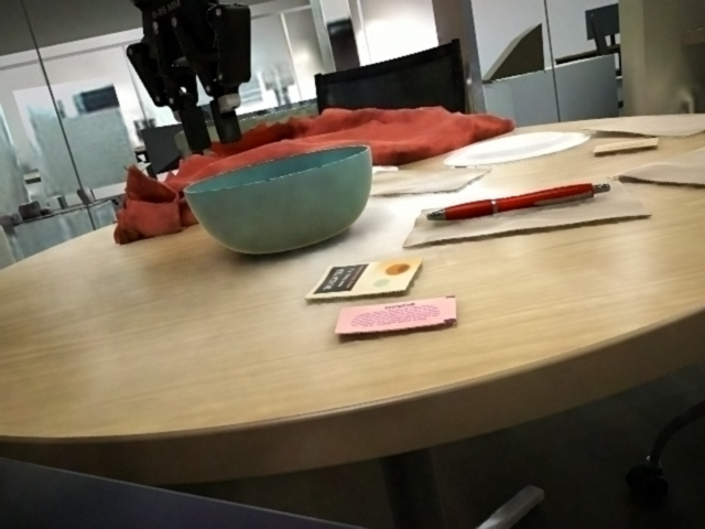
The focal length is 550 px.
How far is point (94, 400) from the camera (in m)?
0.272
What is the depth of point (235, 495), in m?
1.305
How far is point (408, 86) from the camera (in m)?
1.644
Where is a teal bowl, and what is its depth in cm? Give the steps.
Location: (311, 193)
Edge pixels: (200, 223), (371, 184)
Apparent size = √((371 − 200)² + (223 − 184)²) = 175 px
True size ≈ 14.7 cm
Depth = focal length × true size ÷ apparent size = 550 × 14.7 ÷ 175 = 46.2 cm
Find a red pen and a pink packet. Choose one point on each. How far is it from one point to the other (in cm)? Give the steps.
Red pen: pixel (533, 197), depth ≈ 41.8 cm
Pink packet: pixel (372, 319), depth ≈ 28.2 cm
Gap across the image ≈ 15.1 cm
Depth gap = 41.8 − 28.2 = 13.6 cm
Total distance = √(gap across the image² + depth gap²) = √(15.1² + 13.6²) = 20.3 cm
